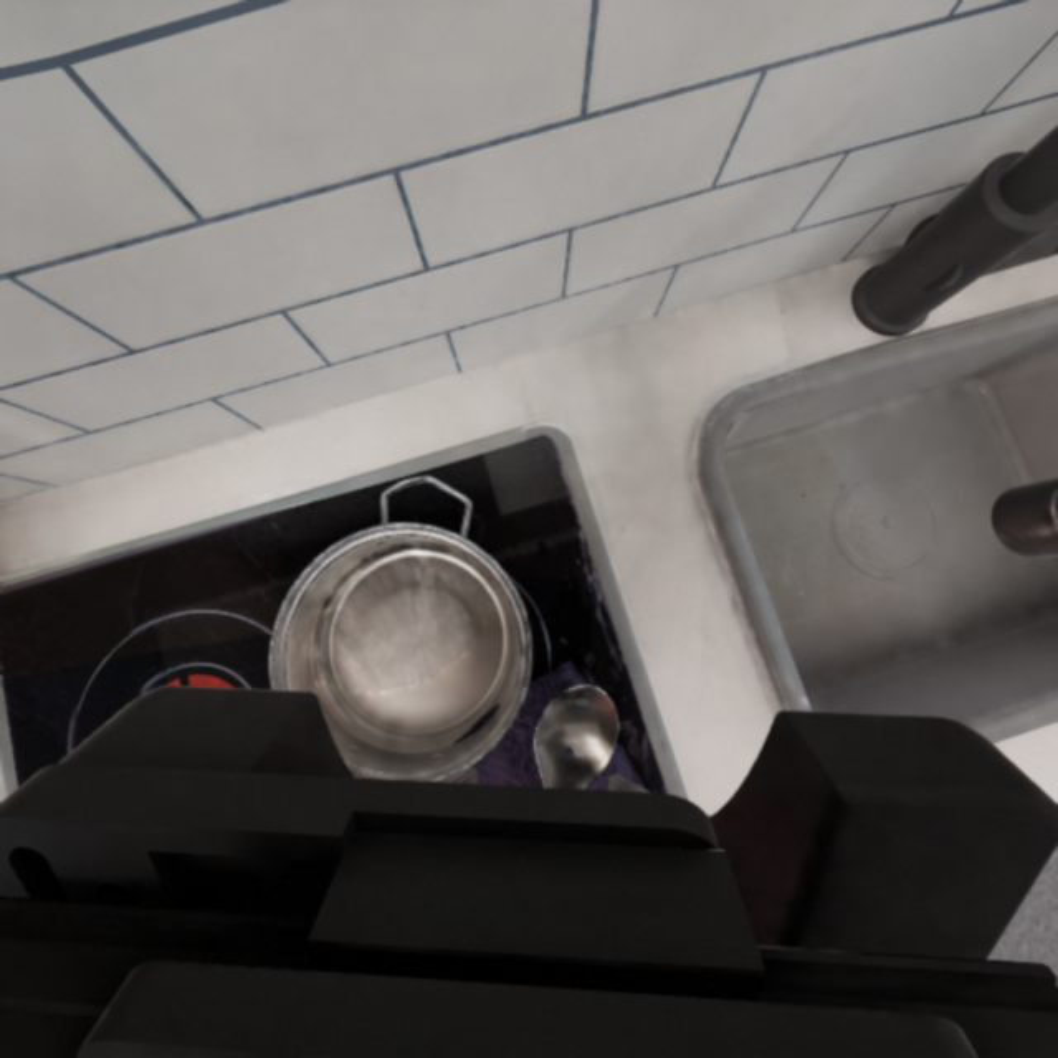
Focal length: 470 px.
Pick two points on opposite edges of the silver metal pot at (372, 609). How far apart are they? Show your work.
True size ≈ 9.9 cm
Edge pixels: (327, 548), (504, 735)
Size in the image = sqrt((504 - 327)^2 + (735 - 548)^2) = 257 px
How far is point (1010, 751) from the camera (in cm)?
20.5
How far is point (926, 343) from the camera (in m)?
0.224
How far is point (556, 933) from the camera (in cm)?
3.1
